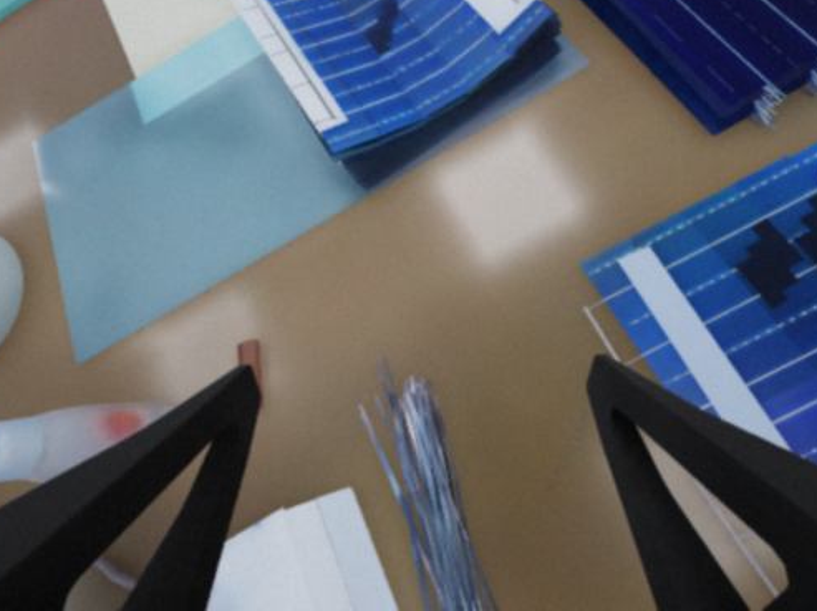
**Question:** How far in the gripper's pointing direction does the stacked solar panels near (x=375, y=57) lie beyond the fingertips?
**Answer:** 9.9 inches

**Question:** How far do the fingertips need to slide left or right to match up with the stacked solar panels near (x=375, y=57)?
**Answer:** Left: 1.2 inches

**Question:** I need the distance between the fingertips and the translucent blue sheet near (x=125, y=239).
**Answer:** 12.5 inches

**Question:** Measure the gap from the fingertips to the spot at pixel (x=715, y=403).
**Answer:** 7.1 inches

